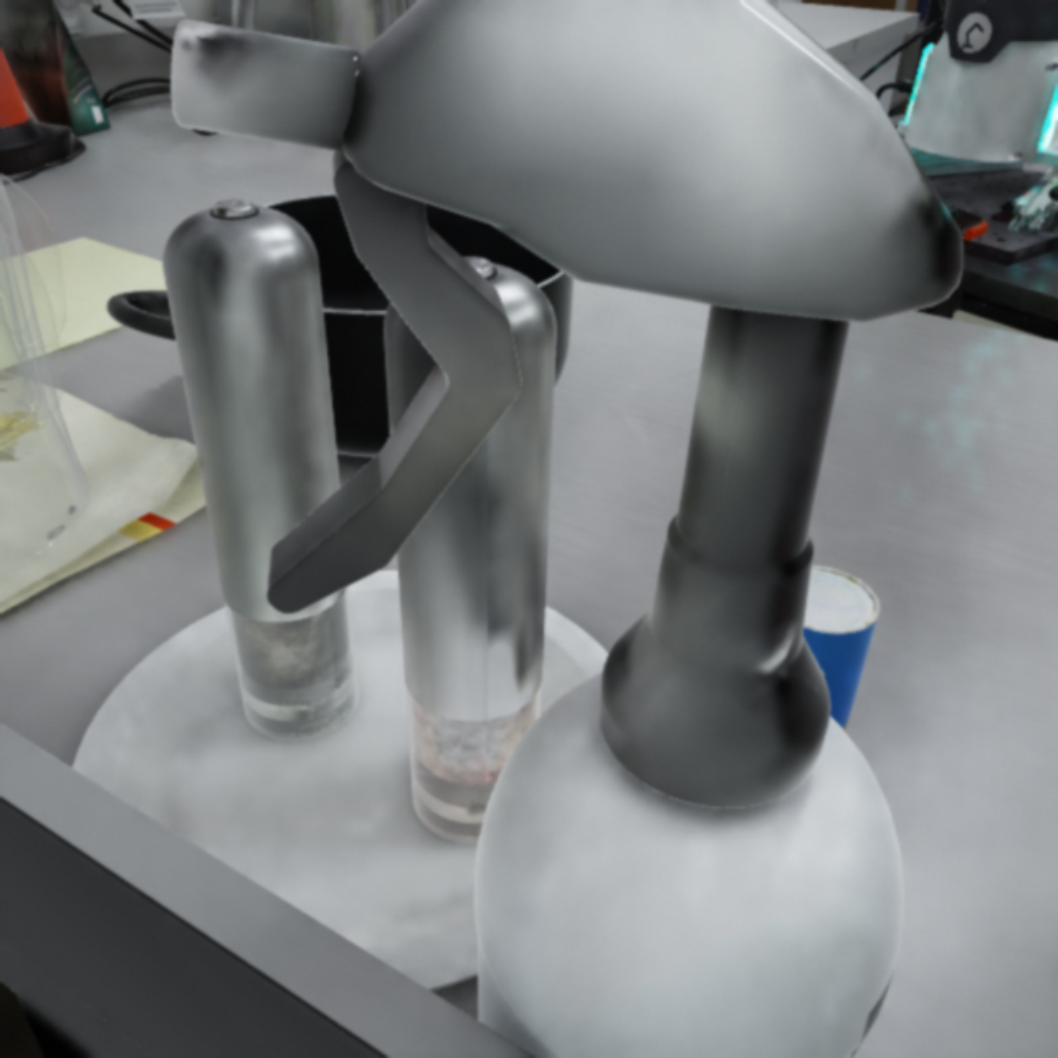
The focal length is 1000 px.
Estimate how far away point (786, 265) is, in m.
0.14
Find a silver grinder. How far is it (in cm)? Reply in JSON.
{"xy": [278, 665], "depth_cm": 39.9}
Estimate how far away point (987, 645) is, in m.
0.49
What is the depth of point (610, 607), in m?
0.51
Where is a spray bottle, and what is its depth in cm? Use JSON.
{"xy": [744, 825], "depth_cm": 19.7}
